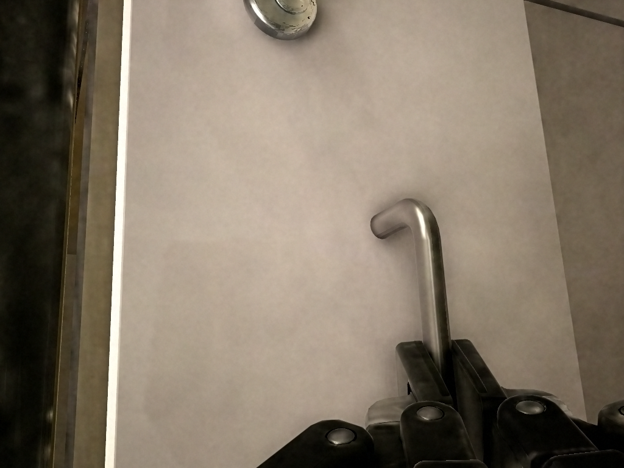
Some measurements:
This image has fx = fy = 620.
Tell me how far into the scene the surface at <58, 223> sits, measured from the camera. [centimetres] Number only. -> 19.4
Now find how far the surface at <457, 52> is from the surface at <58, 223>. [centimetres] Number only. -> 15.1
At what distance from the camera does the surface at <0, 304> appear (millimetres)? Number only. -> 182
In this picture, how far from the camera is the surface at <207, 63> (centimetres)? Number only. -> 18.4
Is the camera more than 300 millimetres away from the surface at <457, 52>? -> no
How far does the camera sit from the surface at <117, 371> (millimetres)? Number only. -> 153
